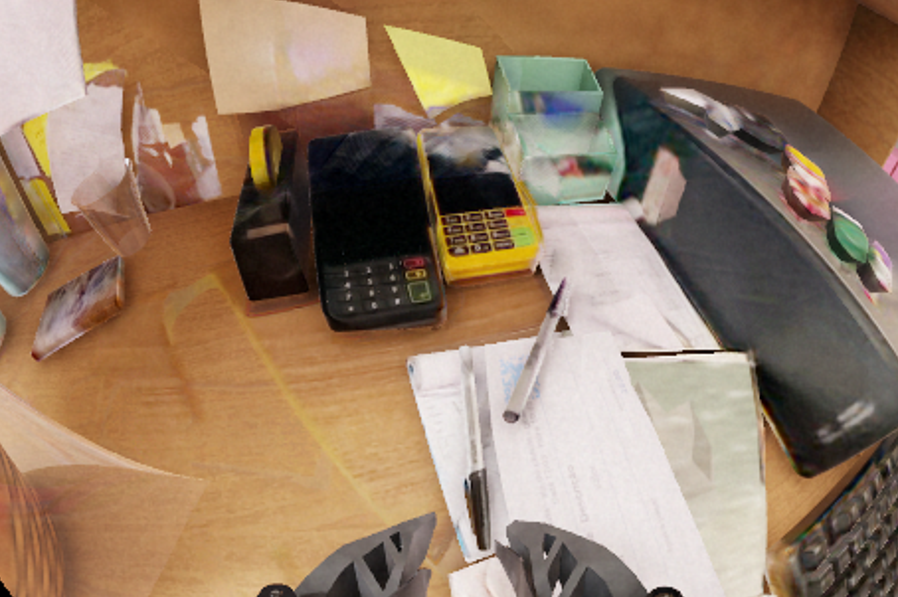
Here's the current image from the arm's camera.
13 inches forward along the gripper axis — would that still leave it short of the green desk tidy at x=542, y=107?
no
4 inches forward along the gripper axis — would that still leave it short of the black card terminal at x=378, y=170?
yes
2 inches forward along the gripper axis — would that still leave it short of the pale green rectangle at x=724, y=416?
yes
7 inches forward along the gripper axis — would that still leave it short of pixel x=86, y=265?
no
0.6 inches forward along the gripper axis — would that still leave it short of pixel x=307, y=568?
yes
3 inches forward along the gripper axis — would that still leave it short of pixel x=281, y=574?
no
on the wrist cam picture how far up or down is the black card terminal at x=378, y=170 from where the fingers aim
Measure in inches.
up: 6.3 inches
